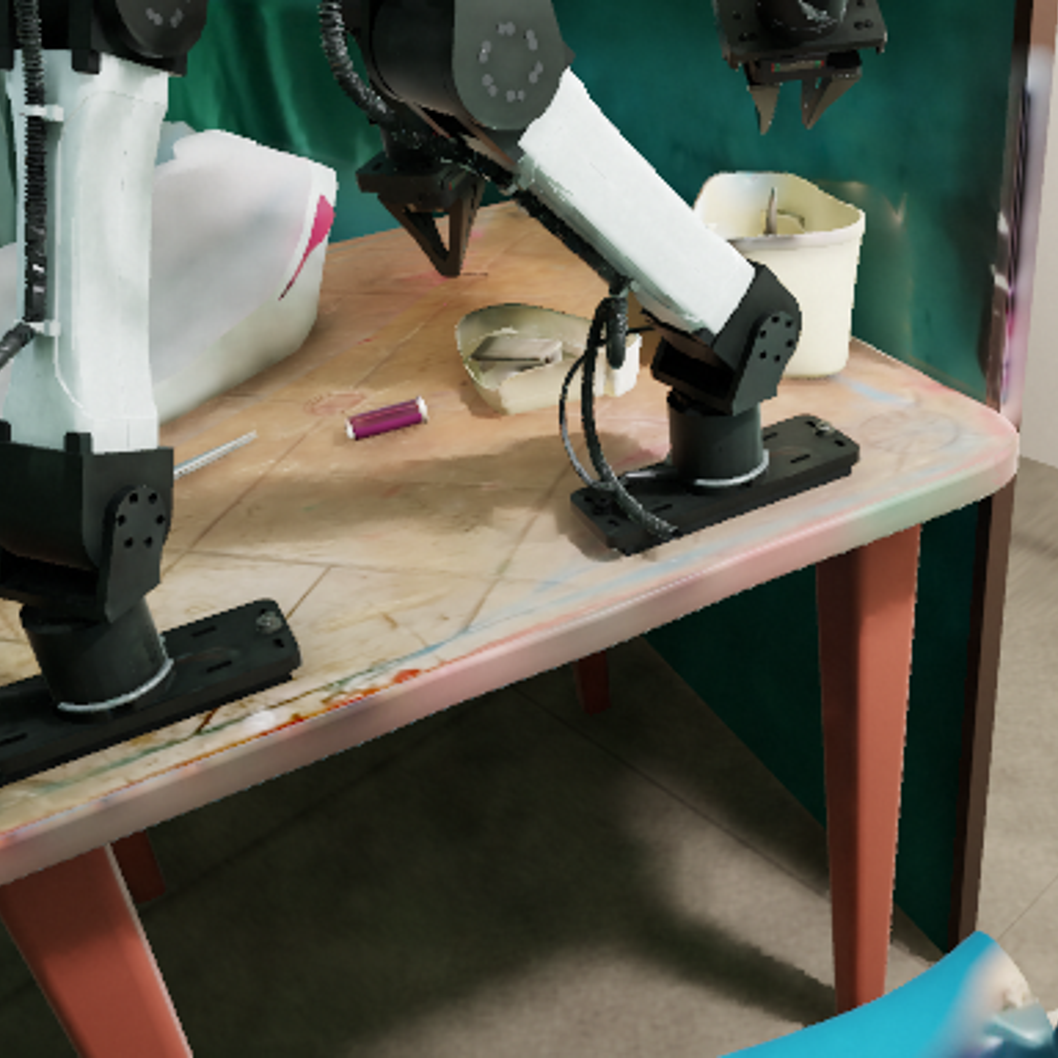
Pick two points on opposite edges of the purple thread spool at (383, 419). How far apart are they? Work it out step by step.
Physical size: about 6.2 cm
Opposite edges: (347, 429), (426, 409)
Apparent size = sqrt((426 - 347)^2 + (429 - 409)^2) = 81 px
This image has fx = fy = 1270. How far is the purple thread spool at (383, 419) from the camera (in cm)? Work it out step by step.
Distance from the camera = focal length * physical size / apparent size = 1270 * 6.2 / 81 = 97.2 cm
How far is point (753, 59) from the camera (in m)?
0.802
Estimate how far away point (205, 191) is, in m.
1.207
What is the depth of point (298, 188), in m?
1.206
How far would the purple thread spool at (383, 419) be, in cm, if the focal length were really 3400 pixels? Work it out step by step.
Distance from the camera = focal length * physical size / apparent size = 3400 * 6.2 / 81 = 260.2 cm
